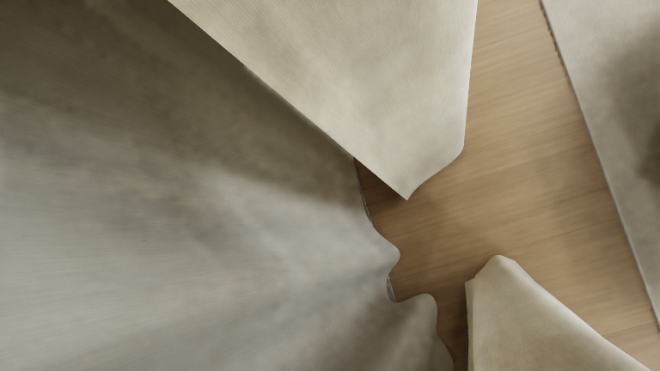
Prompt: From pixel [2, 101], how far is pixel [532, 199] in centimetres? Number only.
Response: 108.8

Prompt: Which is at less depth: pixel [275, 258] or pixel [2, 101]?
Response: pixel [2, 101]

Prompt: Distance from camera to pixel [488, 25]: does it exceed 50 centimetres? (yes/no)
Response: yes

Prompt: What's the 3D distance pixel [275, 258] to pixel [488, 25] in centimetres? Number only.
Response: 97.5

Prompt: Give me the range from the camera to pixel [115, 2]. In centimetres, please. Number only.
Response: 37.4

